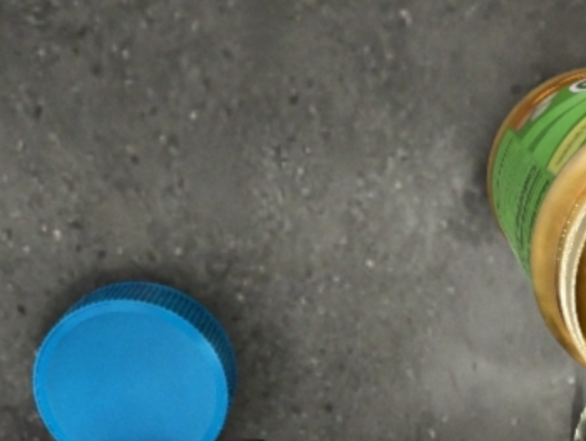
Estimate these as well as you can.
How far back from the lens is the blue jar lid @ column 143, row 398? (Unit: cm) A rough figure will do. Just the number.
32
Please report the distance between the lens and the surface at column 417, row 88. (Unit: cm) A rough figure will do. Just the number.
30
Depth to the surface at column 220, row 361, please. (Unit: cm) A rough figure will do. Just the number.
31
what is distance of the surface at column 245, row 178 to the camera
(Unit: cm) A rough figure will do. Just the number.
31
